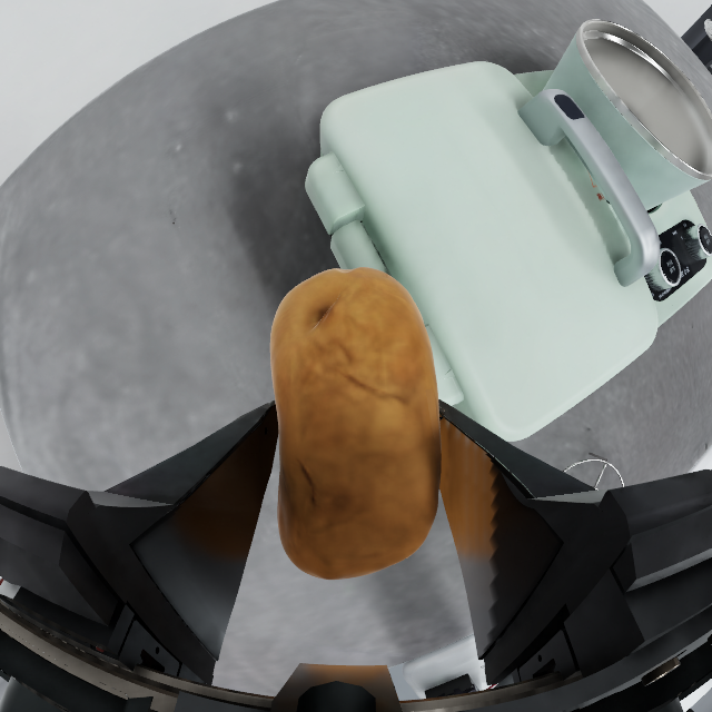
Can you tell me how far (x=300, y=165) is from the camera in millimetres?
282

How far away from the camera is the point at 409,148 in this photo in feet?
0.624

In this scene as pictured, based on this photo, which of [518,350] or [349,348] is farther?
[518,350]

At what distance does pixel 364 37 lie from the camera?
28.8 centimetres

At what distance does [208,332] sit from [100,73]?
15.86 inches

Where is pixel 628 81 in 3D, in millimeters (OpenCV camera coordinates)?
(265, -267, 196)

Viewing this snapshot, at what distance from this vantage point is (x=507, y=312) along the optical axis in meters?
0.186

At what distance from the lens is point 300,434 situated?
0.080 meters

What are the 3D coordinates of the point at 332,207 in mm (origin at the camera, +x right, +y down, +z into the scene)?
(-14, -90, 201)

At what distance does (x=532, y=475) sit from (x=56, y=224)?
46.9 centimetres

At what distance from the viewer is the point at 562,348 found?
18.5 centimetres

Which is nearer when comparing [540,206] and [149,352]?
[540,206]

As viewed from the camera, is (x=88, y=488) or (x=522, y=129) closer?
(x=522, y=129)

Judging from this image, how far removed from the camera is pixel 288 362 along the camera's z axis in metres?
0.085

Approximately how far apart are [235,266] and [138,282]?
0.099 metres

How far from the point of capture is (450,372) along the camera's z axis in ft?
0.641

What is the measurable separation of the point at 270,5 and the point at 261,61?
0.136 metres

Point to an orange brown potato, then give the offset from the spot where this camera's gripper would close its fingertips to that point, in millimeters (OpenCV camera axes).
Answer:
[349,471], offset (0, 7, -30)
